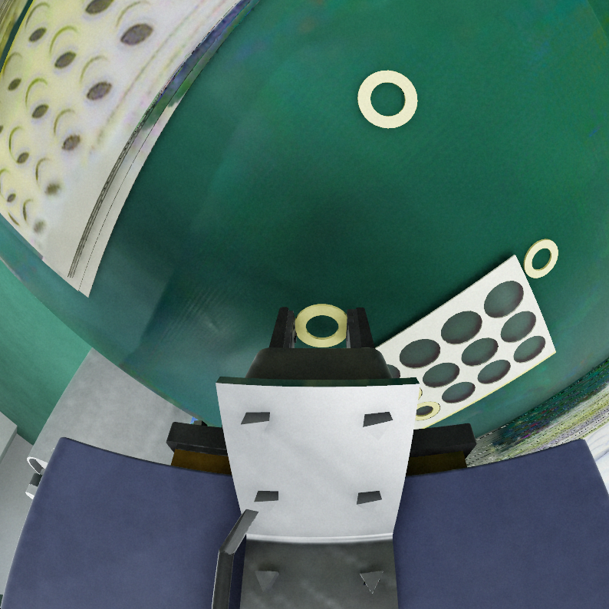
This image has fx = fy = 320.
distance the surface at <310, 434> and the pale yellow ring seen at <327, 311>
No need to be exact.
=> Looks like 9 centimeters.
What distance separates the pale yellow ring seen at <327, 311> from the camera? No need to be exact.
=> The depth is 13 centimeters.
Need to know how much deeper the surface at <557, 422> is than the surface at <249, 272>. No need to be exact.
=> Roughly 4 centimeters farther from the camera.
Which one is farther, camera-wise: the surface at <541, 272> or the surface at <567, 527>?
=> The farther one is the surface at <541, 272>.
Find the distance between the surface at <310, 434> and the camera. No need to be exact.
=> Approximately 4 centimeters.
